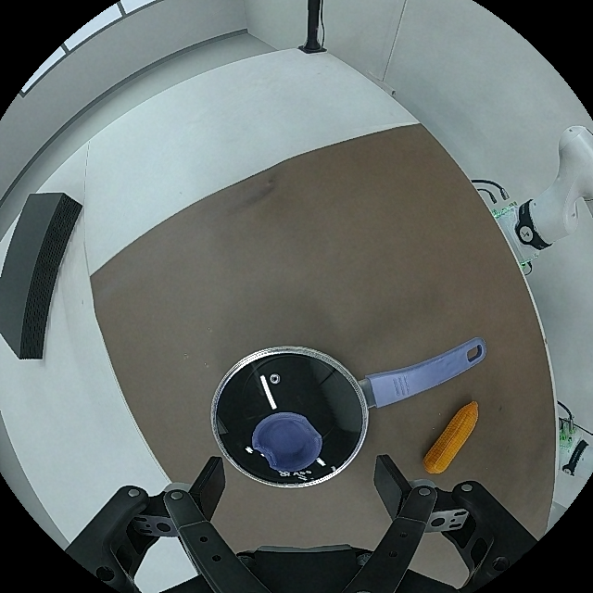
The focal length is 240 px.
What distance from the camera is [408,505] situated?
57 millimetres

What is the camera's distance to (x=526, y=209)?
32.7cm

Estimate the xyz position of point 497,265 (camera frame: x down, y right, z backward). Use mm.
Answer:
(-61, 392, -345)

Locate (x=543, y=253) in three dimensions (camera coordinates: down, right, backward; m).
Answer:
(-0.184, 1.057, -0.609)

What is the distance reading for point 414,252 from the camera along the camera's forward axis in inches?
13.66

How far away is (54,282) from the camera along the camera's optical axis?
339mm

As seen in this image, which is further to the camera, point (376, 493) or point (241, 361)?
point (376, 493)

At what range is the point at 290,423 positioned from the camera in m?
0.194

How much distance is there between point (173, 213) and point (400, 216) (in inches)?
15.38

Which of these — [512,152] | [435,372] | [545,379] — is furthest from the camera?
[512,152]

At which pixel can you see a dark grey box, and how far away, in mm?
(46, 213), 294 mm

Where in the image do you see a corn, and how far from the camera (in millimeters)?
(466, 418), 273 millimeters

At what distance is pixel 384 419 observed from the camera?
1.007 ft

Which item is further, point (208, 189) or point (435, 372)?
point (208, 189)

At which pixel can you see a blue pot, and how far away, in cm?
(418, 378), 23.1 cm

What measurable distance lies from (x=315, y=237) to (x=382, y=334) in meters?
0.175

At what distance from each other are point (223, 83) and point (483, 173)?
1098mm

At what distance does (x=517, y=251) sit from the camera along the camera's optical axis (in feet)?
1.298

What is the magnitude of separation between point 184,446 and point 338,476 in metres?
0.247

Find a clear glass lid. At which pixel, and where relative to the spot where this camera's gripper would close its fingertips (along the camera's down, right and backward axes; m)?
(287, 410), offset (0.012, -0.010, -0.095)

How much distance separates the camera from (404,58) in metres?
0.674
